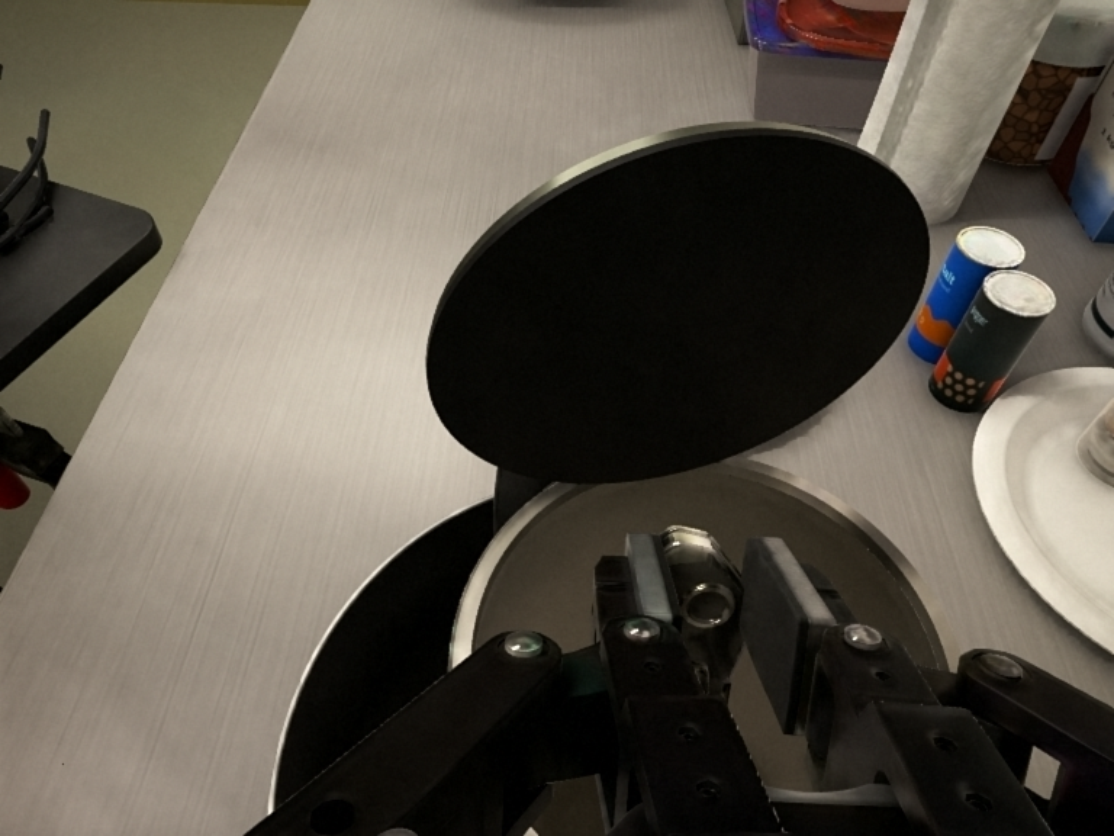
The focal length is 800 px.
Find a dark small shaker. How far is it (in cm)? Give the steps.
Location: (1014, 302)
Edge pixels: (943, 406), (1031, 275)
Size in the image = sqrt((1031 - 943)^2 + (406 - 275)^2) = 158 px
Actual size: about 9.5 cm
Distance = focal length * actual size / size in the image = 800 * 9.5 / 158 = 48.1 cm
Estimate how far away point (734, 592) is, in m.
0.16
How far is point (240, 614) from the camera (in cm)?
42.5
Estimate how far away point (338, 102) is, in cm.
75.7
